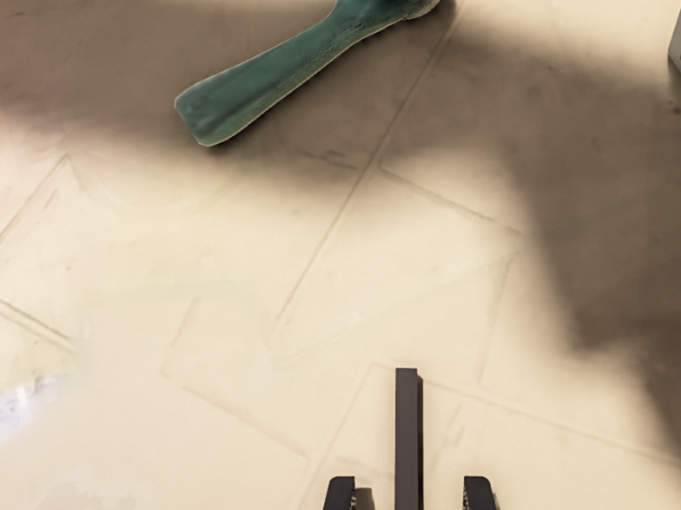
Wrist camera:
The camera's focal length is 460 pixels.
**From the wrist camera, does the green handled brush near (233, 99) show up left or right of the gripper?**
Left.

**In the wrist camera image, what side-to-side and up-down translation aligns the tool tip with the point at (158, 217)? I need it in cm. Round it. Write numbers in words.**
Left: ten centimetres, up: eight centimetres.

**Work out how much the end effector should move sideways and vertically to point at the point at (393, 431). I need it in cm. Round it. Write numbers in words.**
Left: one centimetre, up: one centimetre.

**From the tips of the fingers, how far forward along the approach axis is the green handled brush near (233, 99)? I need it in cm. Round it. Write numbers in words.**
Nine centimetres.

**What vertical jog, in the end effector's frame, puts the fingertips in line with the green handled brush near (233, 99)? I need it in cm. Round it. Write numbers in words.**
Up: thirteen centimetres.

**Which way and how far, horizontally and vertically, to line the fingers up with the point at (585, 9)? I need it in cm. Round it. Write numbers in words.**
Right: nine centimetres, up: seventeen centimetres.

